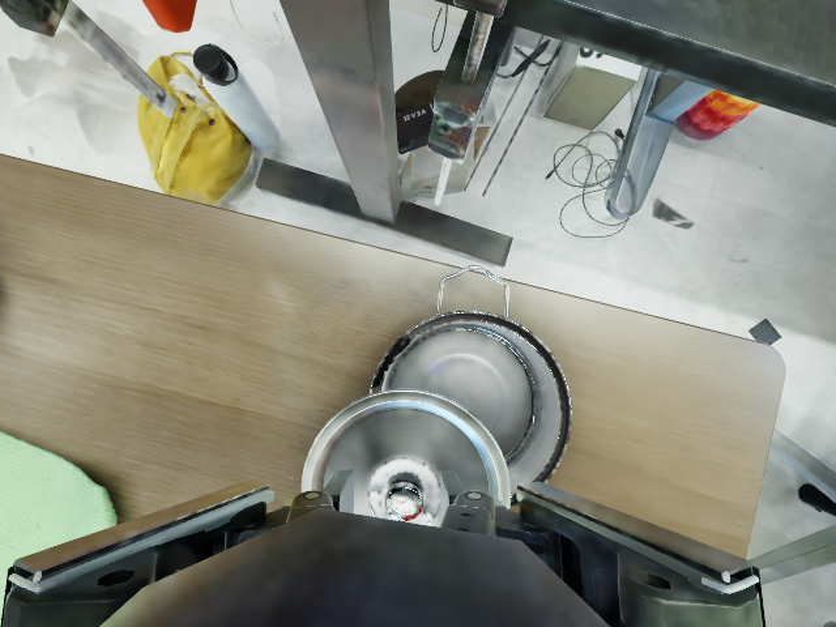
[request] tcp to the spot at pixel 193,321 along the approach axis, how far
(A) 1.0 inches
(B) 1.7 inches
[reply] (B) 1.7 inches
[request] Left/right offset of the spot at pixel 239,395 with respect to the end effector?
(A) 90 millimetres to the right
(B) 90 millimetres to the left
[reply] (B) 90 millimetres to the left
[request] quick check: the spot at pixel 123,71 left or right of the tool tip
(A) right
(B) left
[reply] (B) left
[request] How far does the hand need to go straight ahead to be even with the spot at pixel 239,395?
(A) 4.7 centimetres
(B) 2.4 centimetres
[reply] (A) 4.7 centimetres
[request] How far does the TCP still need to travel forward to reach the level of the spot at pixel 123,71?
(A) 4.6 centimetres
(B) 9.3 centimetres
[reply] (B) 9.3 centimetres
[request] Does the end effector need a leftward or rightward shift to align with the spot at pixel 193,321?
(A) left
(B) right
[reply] (A) left
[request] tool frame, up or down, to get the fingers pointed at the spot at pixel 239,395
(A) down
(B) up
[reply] (B) up
